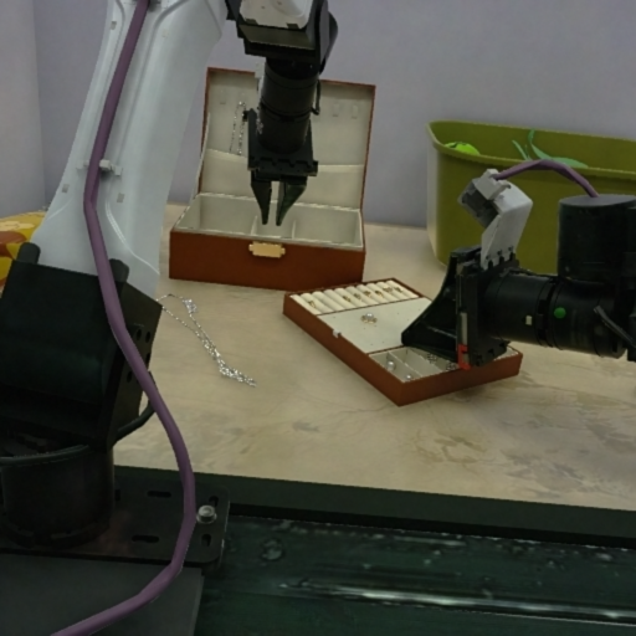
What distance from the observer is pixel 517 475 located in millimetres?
560

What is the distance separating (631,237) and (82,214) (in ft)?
1.238

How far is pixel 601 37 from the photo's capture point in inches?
41.71

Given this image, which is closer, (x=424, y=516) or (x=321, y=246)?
(x=424, y=516)

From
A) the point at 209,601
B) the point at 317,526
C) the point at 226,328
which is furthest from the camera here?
the point at 226,328

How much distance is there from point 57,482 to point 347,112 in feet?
2.346

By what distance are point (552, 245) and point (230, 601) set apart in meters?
0.663

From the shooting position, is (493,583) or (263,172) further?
(263,172)

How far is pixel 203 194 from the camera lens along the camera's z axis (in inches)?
38.31

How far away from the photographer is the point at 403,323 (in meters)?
0.738

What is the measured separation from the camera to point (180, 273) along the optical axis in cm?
84.3

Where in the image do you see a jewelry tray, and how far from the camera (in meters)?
[425, 384], 0.639 meters

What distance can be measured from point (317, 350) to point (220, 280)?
0.615ft

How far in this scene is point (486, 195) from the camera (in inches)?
22.47

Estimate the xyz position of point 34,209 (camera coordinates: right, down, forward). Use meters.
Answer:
(-0.448, -0.172, 1.132)

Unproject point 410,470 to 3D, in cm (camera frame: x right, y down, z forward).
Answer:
(7.1, 11.7, 55.1)

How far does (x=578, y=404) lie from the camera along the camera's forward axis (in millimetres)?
672

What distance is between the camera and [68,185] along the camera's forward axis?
400mm

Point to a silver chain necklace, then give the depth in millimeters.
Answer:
(189, 303), 784 millimeters
